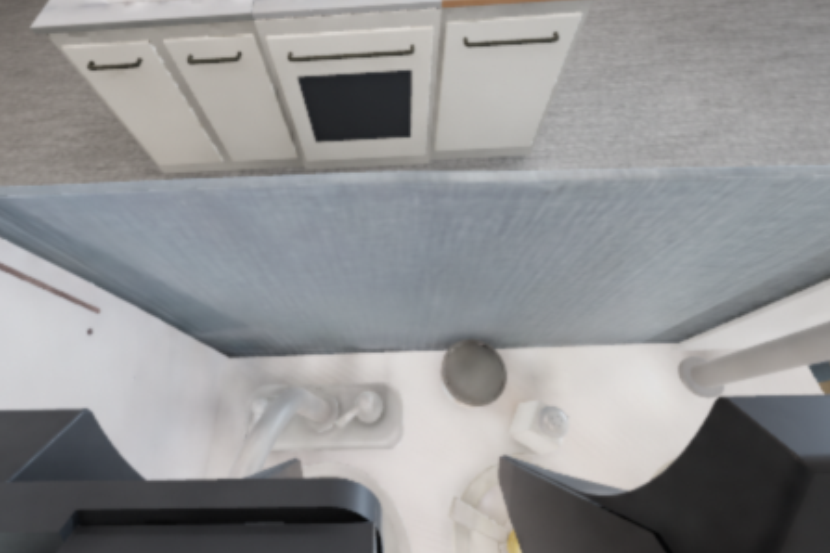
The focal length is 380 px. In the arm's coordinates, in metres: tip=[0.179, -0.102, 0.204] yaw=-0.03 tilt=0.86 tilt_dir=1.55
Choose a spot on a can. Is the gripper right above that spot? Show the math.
Can: at (463, 375)
Spot straight below the gripper: (403, 462)
Offset right in the image: about 0.061 m
Offset up in the image: about 0.072 m
Image right, in the arm's axes = (cos(yaw), sin(yaw)) = (cos(-0.03), sin(-0.03)) = (1.000, -0.030)
Image up, in the arm's axes = (-sin(yaw), cos(yaw)) = (0.030, 1.000)
Move = offset right * image right + offset up * image up = 0.061 * (1.000, -0.030) + 0.072 * (0.030, 1.000) = (0.063, 0.070) m
New position = tip + move = (0.179, -0.102) + (0.063, 0.070) = (0.242, -0.032) m
Length of the move = sqrt(0.063^2 + 0.070^2) = 0.094 m
Lined up (within 0.02 m)? 0.094 >= 0.02, so no
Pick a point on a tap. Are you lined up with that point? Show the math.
Tap: at (257, 450)
Spot straight below the gripper: (403, 462)
Offset right in the image: about -0.091 m
Offset up in the image: about 0.008 m
Image right, in the arm's axes = (cos(yaw), sin(yaw)) = (cos(-0.03), sin(-0.03)) = (1.000, -0.030)
Image up, in the arm's axes = (-sin(yaw), cos(yaw)) = (0.030, 1.000)
Move = offset right * image right + offset up * image up = -0.091 * (1.000, -0.030) + 0.008 * (0.030, 1.000) = (-0.091, 0.011) m
New position = tip + move = (0.179, -0.102) + (-0.091, 0.011) = (0.088, -0.091) m
Length of the move = sqrt((-0.091)^2 + 0.011^2) = 0.092 m
Lined up (within 0.02 m)? 0.092 >= 0.02, so no
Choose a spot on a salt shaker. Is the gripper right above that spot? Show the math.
Salt shaker: at (530, 411)
Spot straight below the gripper: (403, 462)
Offset right in the image: about 0.115 m
Offset up in the image: about 0.038 m
Image right, in the arm's axes = (cos(yaw), sin(yaw)) = (cos(-0.03), sin(-0.03)) = (1.000, -0.030)
Image up, in the arm's axes = (-sin(yaw), cos(yaw)) = (0.030, 1.000)
Move = offset right * image right + offset up * image up = 0.115 * (1.000, -0.030) + 0.038 * (0.030, 1.000) = (0.116, 0.035) m
New position = tip + move = (0.179, -0.102) + (0.116, 0.035) = (0.295, -0.067) m
Length of the move = sqrt(0.116^2 + 0.035^2) = 0.121 m
Lined up (within 0.02 m)? 0.121 >= 0.02, so no
